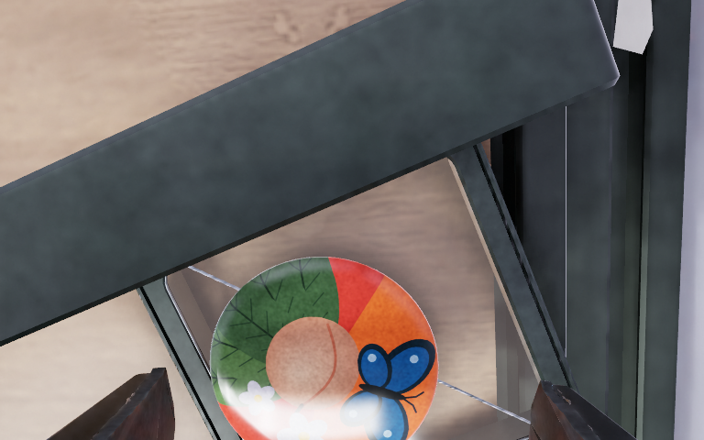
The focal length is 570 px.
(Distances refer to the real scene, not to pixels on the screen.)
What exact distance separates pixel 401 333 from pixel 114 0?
0.08 m

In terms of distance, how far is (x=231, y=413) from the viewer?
0.358 ft

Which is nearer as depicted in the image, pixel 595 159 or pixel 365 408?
pixel 365 408

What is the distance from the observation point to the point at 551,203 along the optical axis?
0.12 metres

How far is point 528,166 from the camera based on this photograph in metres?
0.12

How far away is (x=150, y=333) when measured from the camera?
0.12 metres

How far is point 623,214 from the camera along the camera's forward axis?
0.530 ft

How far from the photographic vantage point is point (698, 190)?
160mm

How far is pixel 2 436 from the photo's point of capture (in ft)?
0.42

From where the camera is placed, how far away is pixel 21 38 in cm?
11.1

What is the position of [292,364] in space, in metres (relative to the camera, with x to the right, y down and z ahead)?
(-0.011, 0.027, 0.106)

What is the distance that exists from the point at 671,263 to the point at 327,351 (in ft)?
0.34

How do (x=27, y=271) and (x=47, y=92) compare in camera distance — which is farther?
(x=47, y=92)

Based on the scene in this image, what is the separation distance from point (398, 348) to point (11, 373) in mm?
85

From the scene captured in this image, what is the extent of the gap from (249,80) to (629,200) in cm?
15.0

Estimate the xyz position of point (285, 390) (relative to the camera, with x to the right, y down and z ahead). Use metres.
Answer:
(-0.012, 0.032, 0.107)
